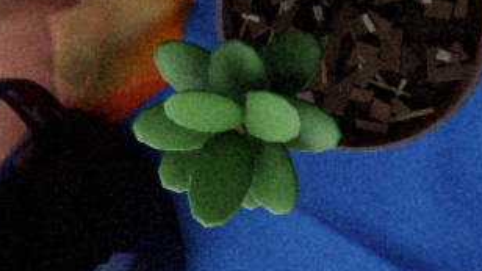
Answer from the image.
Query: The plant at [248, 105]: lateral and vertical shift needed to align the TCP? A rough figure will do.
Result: I'd say 4 cm to the left and 0 cm up.
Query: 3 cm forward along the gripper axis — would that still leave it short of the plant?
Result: Yep.
